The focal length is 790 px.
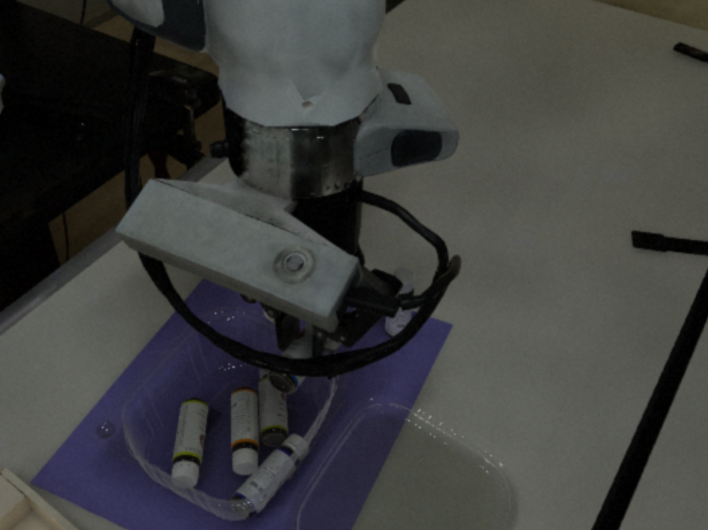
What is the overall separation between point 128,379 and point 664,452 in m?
0.487

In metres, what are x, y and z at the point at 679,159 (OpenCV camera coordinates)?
(0.415, -0.135, 1.031)

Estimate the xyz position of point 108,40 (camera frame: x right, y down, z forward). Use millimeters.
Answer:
(-354, -323, 1135)

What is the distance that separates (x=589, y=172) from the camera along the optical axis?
1.002 m

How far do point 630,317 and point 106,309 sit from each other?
21.08 inches

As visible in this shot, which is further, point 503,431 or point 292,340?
point 503,431

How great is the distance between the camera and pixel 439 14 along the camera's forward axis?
1302 mm

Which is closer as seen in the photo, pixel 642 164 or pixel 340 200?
pixel 340 200

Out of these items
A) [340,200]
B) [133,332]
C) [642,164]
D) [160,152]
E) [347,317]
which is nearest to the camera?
[340,200]

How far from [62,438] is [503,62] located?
0.834 meters

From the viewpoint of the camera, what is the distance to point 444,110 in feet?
1.504

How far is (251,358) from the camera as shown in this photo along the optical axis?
18.88 inches

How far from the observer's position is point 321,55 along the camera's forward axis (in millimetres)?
376

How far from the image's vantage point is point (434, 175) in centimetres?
98.5

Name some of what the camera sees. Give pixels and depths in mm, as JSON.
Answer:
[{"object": "small white bottle", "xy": [195, 436], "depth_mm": 660}, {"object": "white-labeled bottle", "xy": [249, 428], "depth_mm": 668}]

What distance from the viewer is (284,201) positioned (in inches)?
17.04

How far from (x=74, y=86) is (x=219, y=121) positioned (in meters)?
1.306

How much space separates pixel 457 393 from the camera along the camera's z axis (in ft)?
2.428
